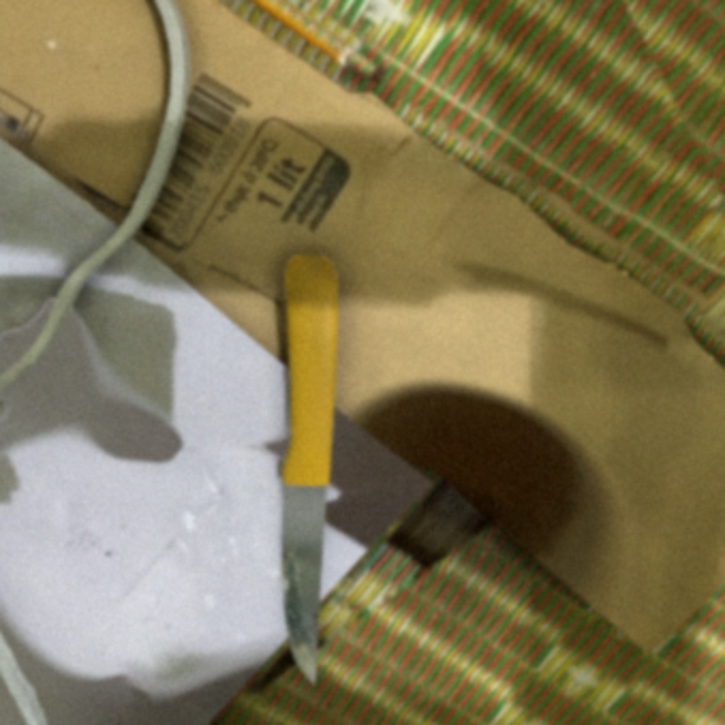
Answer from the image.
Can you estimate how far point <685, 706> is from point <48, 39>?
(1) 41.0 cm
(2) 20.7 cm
(1) 41.0 cm

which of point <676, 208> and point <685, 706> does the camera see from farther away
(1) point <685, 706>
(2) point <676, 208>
(1) point <685, 706>

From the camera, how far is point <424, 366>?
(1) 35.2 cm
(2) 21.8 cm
(1) 35.2 cm

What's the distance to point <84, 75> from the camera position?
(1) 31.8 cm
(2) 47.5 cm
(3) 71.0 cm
(1) 31.8 cm

